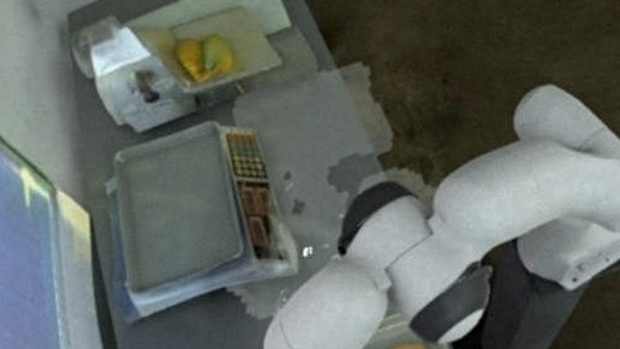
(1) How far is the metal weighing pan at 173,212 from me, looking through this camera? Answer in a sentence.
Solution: In camera coordinates, the metal weighing pan at 173,212 has a depth of 1.30 m.
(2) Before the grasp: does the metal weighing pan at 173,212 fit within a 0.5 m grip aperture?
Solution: yes
